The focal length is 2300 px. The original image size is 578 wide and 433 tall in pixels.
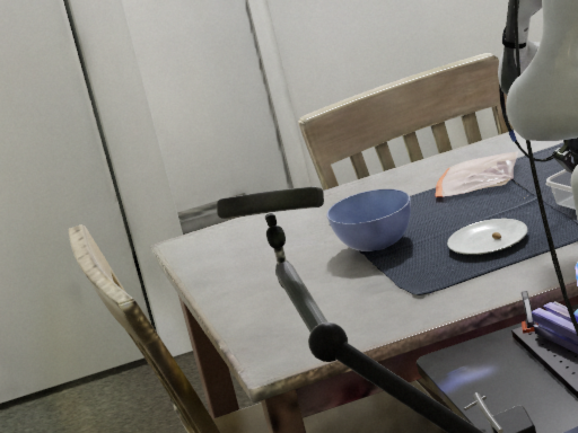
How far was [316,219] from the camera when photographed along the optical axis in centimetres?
424.8

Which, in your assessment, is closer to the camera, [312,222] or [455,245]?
[455,245]

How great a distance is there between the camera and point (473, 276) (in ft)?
12.577

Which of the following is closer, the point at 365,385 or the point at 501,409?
the point at 501,409

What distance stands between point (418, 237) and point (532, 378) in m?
0.615

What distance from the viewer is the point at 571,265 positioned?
3792 mm

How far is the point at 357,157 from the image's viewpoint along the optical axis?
444.1cm

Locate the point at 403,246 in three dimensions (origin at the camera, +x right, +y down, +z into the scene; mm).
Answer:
(201, 52, 4025)

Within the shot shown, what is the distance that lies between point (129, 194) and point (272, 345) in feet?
5.994

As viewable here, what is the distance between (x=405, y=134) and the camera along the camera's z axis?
4485mm

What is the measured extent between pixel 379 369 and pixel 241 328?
729 mm

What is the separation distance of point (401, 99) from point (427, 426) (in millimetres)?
736

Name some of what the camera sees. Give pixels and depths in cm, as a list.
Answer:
- white plate (480, 237): 397.2 cm
- blue bowl (368, 220): 410.8 cm
- chair (186, 400): 381.0 cm

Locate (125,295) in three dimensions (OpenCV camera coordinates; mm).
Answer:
(-265, 129, 3736)

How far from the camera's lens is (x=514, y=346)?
360.5 centimetres

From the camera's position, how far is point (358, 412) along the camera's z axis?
13.631 feet

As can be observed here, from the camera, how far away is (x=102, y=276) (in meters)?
3.839

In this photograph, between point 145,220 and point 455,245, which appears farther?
point 145,220
